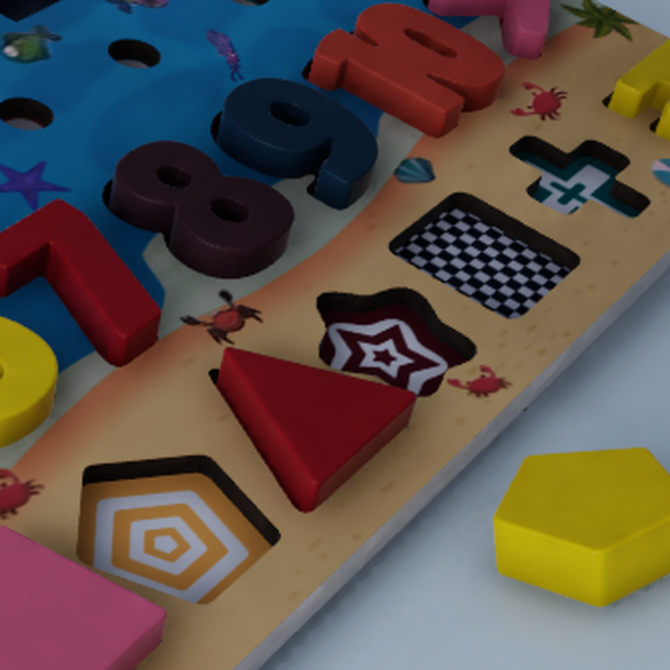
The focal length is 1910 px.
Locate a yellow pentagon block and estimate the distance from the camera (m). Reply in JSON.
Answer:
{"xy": [636, 528], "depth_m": 0.328}

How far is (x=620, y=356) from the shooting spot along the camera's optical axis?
0.410m

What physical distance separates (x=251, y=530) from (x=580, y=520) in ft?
0.192

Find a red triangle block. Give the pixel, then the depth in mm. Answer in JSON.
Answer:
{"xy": [311, 464], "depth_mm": 340}

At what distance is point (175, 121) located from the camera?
0.428 metres

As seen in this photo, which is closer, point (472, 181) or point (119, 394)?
point (119, 394)

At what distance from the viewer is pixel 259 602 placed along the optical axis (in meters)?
0.322

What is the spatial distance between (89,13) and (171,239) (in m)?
0.085

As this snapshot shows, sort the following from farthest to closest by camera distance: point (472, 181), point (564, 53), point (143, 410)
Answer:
point (564, 53), point (472, 181), point (143, 410)

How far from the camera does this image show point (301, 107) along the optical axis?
43.0 cm

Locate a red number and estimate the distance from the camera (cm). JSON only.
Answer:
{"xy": [133, 313], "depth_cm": 36.2}

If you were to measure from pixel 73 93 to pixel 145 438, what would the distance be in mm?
111

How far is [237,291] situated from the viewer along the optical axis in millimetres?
386

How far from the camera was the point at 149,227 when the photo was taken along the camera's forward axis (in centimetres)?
39.5

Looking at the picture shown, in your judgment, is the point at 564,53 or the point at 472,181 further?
the point at 564,53

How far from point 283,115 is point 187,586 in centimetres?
14.0

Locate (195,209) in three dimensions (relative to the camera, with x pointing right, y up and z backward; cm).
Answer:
(-2.8, 2.5, -39.2)

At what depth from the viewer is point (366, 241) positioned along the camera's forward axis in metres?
0.408

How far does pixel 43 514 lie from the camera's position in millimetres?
327

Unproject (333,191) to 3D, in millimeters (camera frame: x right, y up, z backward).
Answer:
(0, 31, -414)
